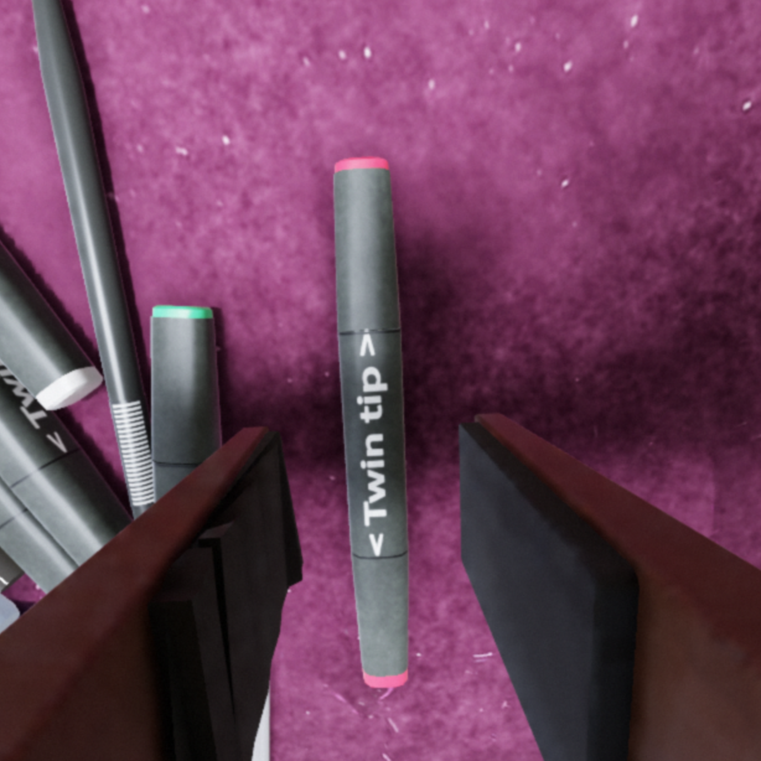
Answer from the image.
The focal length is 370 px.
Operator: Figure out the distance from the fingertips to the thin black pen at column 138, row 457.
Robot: about 7.0 cm
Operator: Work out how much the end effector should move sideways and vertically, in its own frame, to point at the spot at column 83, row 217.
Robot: left by 6.9 cm; up by 5.3 cm
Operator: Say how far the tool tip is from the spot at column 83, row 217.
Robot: about 9.4 cm
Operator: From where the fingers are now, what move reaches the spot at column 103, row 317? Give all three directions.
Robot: left by 6.6 cm; up by 3.0 cm; forward by 3.4 cm
